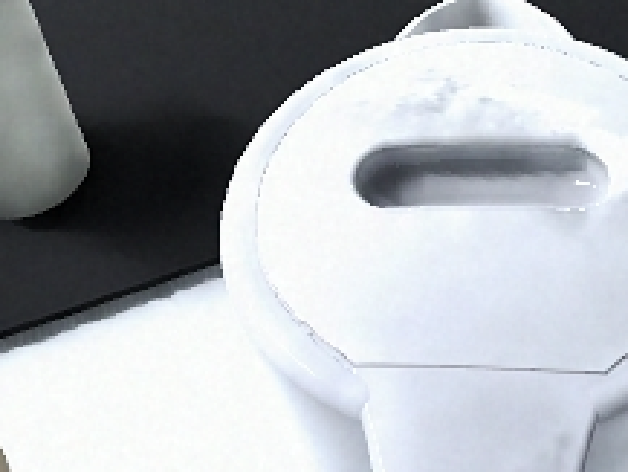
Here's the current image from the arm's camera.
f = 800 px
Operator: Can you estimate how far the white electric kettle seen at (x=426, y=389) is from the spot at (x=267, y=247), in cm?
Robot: 5 cm.
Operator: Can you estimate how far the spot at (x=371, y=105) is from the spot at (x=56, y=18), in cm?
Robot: 36 cm.
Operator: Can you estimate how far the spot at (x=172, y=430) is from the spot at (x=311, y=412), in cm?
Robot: 18 cm.
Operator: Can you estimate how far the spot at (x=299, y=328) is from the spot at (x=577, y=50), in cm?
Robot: 11 cm.
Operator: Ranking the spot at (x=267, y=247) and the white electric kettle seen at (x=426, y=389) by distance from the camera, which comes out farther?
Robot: The spot at (x=267, y=247).
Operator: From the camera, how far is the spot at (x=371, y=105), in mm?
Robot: 202 mm.
